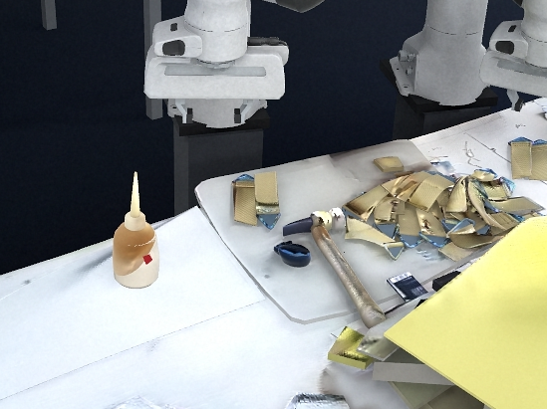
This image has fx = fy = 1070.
true distance pixel column 543, row 162 to the hammer at column 359, row 297 (feet): 2
pixel column 452, row 296 range from camera (feet): 4
camera depth of the hammer at column 359, row 297 (feet): 5
spatial distance pixel column 464, row 86 to the dark card at column 403, row 287 (feet): 2
